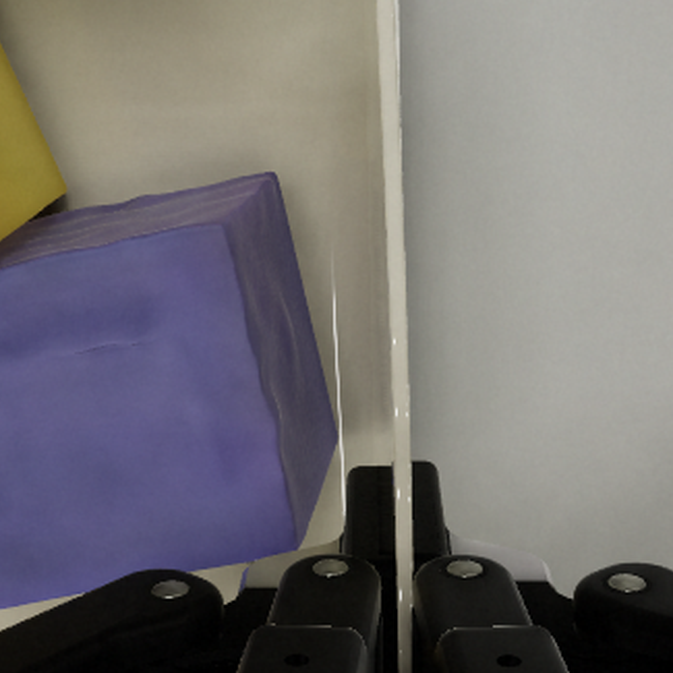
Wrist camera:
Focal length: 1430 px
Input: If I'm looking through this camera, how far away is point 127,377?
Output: Close to 242 millimeters.
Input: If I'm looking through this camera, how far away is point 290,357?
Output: Close to 266 millimeters.
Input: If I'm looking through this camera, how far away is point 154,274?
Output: Close to 237 millimeters.
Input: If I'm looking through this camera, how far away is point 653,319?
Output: Close to 310 millimeters.
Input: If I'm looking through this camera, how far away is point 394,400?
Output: Close to 164 millimeters.
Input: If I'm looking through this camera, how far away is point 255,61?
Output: Close to 285 millimeters.
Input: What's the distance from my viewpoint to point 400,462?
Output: It's 166 millimeters away.
